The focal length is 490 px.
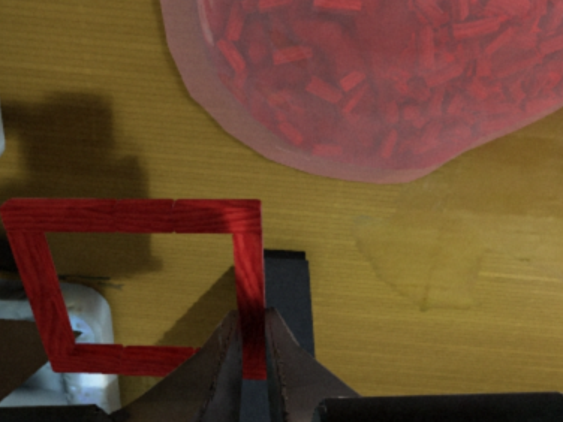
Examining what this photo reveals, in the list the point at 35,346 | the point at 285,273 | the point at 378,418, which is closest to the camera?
the point at 378,418

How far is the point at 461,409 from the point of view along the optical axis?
0.033 meters

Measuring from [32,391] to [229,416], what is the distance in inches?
20.02

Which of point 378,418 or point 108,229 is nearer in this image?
point 378,418

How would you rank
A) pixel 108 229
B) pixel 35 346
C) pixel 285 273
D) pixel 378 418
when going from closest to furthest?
pixel 378 418
pixel 108 229
pixel 35 346
pixel 285 273

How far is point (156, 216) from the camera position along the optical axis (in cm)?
12.8

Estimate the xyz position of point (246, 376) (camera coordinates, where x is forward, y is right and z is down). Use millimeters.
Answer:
(156, -11, 52)

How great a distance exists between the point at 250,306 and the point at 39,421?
11.0 centimetres

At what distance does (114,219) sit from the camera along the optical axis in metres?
0.129

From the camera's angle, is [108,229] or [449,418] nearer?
[449,418]

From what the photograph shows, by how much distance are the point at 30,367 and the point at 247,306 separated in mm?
250

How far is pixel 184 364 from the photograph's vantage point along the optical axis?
0.323 ft

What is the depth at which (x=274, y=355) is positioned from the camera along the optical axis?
0.102m

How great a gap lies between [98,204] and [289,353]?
6.5 centimetres

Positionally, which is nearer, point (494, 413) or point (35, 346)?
point (494, 413)

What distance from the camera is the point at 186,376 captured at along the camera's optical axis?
9.2cm

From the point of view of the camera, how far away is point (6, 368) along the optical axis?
1.050ft

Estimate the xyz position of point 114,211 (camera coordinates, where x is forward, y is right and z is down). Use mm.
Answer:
(127, -44, 0)

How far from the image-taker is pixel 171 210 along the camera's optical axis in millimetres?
127

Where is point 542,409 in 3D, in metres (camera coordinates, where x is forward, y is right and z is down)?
(0.033, 0.017, 0.013)

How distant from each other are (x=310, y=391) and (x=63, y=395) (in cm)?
53.3

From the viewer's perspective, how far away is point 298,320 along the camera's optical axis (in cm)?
37.1
